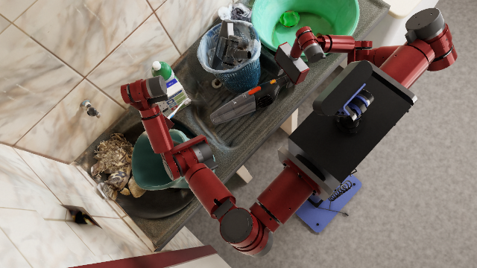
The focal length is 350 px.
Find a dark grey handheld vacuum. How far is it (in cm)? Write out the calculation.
Location: (268, 96)
Edge pixels: (267, 81), (275, 99)
Span in pixels = √((275 - 267)² + (99 - 81)²) = 20 px
Real span ≈ 8.4 cm
Distance = focal length × real span / span in pixels = 350 × 8.4 / 20 = 147.0 cm
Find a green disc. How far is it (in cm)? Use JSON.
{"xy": [291, 19], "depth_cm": 177.8}
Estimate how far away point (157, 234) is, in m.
1.441
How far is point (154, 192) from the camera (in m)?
1.689
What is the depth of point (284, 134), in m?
2.361
